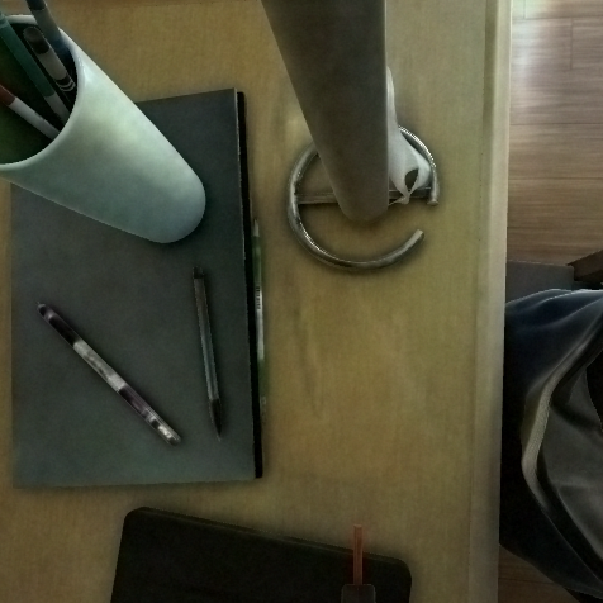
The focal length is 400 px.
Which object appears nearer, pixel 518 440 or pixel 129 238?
pixel 518 440

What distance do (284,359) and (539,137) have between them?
1097 millimetres

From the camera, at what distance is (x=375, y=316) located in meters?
0.347

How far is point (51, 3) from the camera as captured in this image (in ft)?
1.565

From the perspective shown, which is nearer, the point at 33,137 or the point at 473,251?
the point at 33,137

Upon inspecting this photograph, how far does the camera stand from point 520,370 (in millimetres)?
358

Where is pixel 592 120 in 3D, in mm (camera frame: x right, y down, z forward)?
(792, -483, 1046)

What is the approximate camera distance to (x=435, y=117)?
1.188 feet

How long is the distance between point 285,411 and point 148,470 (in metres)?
0.126

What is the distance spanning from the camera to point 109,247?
1.288 feet

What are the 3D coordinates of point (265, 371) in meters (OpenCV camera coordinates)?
(-0.030, 0.066, 0.363)

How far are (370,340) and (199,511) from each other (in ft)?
0.709

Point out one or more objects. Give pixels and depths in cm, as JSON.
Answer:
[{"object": "pen", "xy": [217, 409], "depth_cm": 33.9}, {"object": "silver holder", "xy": [302, 233], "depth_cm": 36.3}]

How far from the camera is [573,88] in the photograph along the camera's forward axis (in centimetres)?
107.1

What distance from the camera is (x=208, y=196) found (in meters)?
0.378

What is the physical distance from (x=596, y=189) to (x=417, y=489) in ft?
3.564

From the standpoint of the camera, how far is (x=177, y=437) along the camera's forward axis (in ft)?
1.129

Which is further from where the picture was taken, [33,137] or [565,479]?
[33,137]
